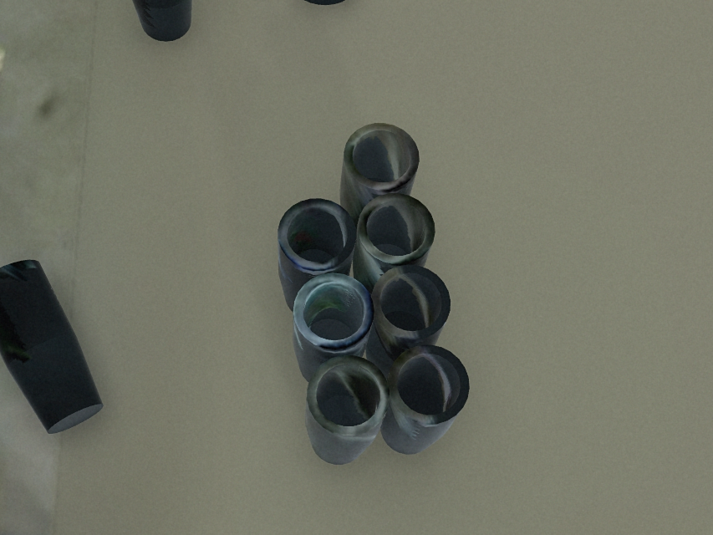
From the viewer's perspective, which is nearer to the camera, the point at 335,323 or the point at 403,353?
the point at 403,353

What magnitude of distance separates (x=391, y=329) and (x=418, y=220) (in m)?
0.04

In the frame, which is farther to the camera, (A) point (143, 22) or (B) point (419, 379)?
(A) point (143, 22)

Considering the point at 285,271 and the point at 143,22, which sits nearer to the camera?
the point at 285,271

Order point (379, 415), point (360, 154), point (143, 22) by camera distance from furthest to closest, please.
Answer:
point (143, 22)
point (360, 154)
point (379, 415)

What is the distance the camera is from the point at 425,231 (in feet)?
1.09

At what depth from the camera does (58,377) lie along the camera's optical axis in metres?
0.34

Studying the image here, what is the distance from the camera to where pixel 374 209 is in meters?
0.33

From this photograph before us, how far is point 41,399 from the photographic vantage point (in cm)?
33.6

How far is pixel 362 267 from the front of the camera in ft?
1.11

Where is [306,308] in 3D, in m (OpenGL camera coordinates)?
(-0.015, -0.013, -0.328)

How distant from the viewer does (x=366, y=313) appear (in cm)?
31.7

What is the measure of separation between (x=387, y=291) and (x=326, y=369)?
0.04 meters

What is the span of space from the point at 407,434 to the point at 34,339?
4.70 inches

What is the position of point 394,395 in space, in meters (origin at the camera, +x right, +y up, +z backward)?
(0.011, -0.037, -0.309)

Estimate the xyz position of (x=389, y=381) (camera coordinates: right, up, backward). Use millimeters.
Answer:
(9, -33, -310)

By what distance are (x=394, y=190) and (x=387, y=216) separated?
1.1 cm

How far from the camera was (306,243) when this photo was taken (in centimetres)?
35.4

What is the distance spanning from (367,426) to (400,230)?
73 millimetres

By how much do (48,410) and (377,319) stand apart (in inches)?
4.19

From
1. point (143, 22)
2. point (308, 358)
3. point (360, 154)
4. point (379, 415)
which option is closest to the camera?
point (379, 415)

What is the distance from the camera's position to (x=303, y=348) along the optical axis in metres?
0.32

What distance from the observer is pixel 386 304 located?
0.34m
